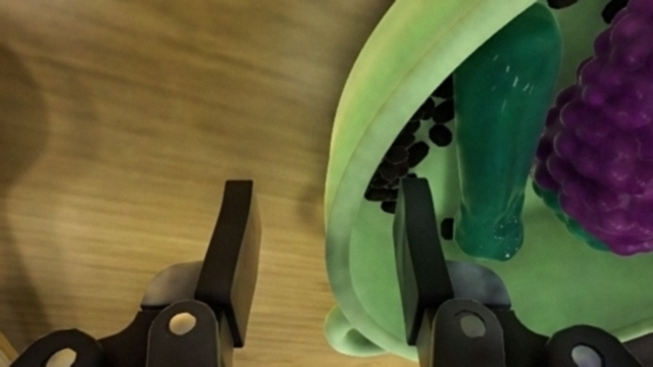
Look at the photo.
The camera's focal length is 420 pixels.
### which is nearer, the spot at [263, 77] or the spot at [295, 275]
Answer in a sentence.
Measured from the camera, the closer of the spot at [263, 77] and the spot at [295, 275] is the spot at [263, 77].

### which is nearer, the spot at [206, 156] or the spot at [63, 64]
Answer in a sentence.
Measured from the camera, the closer of the spot at [206, 156] and the spot at [63, 64] is the spot at [63, 64].

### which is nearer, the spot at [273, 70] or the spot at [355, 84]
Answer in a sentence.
Measured from the camera, the closer of the spot at [273, 70] and the spot at [355, 84] is the spot at [355, 84].

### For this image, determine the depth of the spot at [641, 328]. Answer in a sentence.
In camera coordinates, the spot at [641, 328] has a depth of 15.3 centimetres.

